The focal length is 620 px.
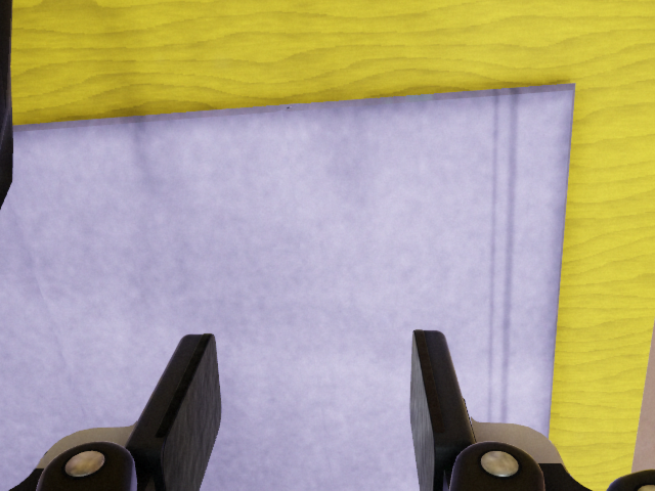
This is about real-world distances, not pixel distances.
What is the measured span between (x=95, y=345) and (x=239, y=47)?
0.312 ft

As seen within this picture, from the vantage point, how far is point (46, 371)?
18.7 cm

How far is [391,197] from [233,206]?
4.1cm

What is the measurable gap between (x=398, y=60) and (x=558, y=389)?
0.365ft

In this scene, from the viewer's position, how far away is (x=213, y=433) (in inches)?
4.92

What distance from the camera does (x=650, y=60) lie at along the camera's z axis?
0.474 ft

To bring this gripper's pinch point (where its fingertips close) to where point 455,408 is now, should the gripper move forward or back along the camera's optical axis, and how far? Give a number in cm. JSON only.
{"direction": "back", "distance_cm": 3.3}

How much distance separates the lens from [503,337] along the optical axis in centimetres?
17.5

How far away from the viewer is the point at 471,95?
0.480ft

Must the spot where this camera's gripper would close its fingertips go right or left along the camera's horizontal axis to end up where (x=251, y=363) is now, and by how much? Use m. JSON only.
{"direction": "left", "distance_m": 0.020}

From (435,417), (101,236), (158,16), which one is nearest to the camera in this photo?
(435,417)

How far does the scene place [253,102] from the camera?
0.504 ft

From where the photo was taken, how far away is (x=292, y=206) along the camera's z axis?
0.161 m

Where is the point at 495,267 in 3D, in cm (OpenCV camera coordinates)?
(4.5, 0.6, 16.5)

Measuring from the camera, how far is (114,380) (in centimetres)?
18.7

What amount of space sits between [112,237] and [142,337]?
0.032 m

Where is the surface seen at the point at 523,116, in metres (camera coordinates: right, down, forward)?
(0.047, -0.031, 0.147)

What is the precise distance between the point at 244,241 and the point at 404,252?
43 mm

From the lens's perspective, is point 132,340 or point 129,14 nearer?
point 129,14

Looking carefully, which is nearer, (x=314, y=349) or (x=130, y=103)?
(x=130, y=103)

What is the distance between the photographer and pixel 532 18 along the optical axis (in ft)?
0.465

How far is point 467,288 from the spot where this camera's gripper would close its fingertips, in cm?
5.8

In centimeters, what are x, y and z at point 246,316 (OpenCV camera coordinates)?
(-2.3, 2.0, 17.6)

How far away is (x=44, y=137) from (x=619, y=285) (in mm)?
157

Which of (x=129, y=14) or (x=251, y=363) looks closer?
(x=129, y=14)

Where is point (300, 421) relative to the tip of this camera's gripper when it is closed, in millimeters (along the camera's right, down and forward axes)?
(-6, 29, 62)

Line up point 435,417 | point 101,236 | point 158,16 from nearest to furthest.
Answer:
point 435,417 < point 158,16 < point 101,236
